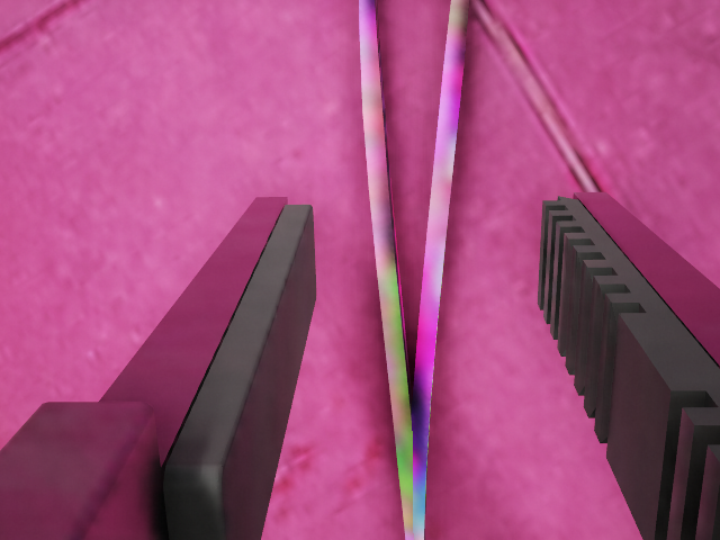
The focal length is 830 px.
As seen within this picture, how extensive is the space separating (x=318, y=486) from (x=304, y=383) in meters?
0.015

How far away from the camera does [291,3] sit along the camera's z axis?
12.0cm

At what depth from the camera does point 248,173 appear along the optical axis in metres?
0.120

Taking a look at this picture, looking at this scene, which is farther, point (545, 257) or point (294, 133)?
point (294, 133)

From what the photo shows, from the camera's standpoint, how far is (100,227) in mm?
123

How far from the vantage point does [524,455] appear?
0.115 metres

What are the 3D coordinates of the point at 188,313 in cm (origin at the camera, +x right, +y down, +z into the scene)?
(-1.3, 0.3, 6.2)

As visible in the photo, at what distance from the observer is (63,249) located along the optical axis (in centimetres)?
12.3

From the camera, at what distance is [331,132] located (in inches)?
4.68

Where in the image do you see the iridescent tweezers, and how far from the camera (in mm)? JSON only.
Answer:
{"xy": [408, 434], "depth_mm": 110}

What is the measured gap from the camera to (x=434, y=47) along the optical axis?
4.62 inches

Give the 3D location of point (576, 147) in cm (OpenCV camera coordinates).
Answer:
(3.0, -1.7, 11.5)

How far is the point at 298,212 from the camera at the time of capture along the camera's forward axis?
90mm

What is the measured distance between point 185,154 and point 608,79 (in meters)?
0.060

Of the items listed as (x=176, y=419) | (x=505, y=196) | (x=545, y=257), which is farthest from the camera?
(x=505, y=196)

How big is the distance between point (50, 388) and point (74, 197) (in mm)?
29

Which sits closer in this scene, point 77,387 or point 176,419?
point 176,419
